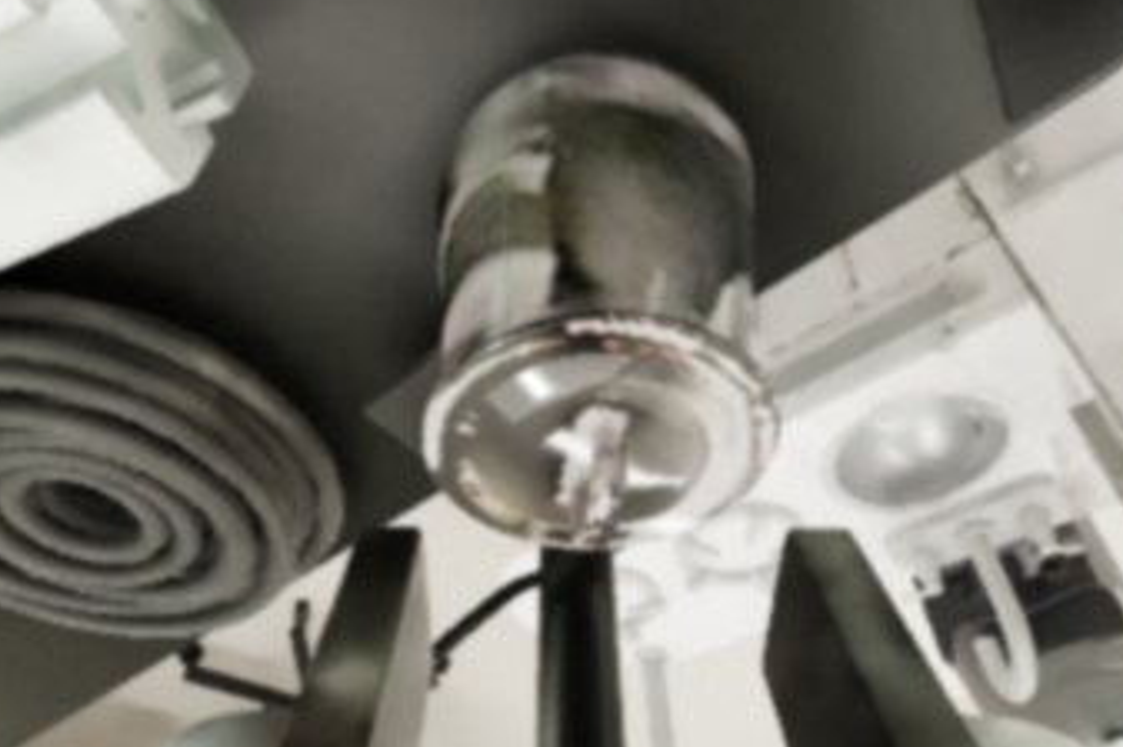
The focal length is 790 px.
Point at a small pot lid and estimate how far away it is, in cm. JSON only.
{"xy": [631, 425], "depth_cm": 11.4}
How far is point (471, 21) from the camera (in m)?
0.14
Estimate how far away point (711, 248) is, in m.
0.12
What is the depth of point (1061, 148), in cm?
61.6
